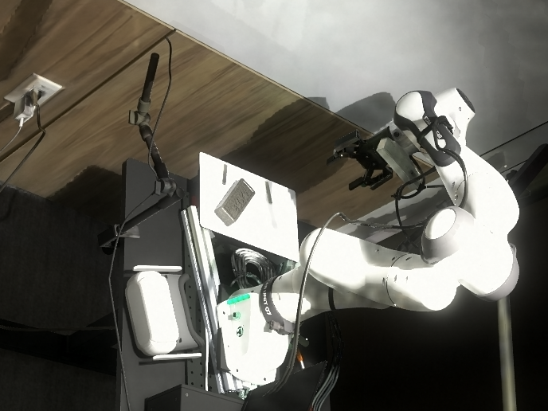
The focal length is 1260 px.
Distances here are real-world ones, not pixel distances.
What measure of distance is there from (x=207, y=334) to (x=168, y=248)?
213 millimetres

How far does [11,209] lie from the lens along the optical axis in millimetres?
3529

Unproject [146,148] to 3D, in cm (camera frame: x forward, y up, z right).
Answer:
(337.3, 15.3, -34.3)

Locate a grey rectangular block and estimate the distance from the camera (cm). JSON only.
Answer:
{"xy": [236, 199], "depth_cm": 293.1}

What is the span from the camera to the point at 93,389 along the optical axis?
3489 millimetres

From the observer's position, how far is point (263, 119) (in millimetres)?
3231

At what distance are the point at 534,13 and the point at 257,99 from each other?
0.727 meters

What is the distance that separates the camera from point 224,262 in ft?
9.617

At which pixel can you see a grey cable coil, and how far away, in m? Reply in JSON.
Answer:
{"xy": [269, 270], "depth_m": 3.002}

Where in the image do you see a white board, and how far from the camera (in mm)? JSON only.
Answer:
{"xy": [268, 212], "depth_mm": 3029}

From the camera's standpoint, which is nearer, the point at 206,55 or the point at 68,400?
the point at 206,55

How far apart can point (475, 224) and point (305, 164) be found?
112.8 centimetres

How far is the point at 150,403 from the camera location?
2611 mm

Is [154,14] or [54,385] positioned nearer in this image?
[154,14]

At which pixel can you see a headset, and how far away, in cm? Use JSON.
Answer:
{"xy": [158, 335], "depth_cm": 261.6}

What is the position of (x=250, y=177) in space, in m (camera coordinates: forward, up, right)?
(3.037, 0.068, -0.057)

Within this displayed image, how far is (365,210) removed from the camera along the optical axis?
3620 millimetres

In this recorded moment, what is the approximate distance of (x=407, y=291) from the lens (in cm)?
239.2

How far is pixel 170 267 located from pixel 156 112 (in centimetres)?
61.2

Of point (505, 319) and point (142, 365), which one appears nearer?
point (142, 365)

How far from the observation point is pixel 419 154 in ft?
10.980
